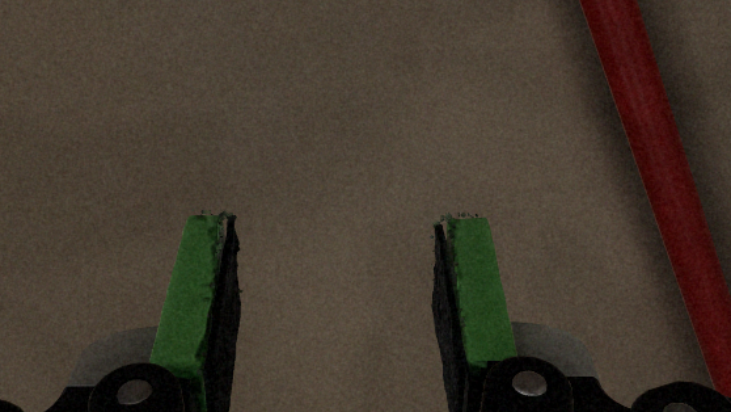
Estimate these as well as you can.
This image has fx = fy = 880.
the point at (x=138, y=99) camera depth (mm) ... 211
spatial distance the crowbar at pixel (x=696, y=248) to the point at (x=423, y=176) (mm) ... 69
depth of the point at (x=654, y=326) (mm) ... 242
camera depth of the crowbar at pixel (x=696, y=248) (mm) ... 217
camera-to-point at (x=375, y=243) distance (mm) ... 230
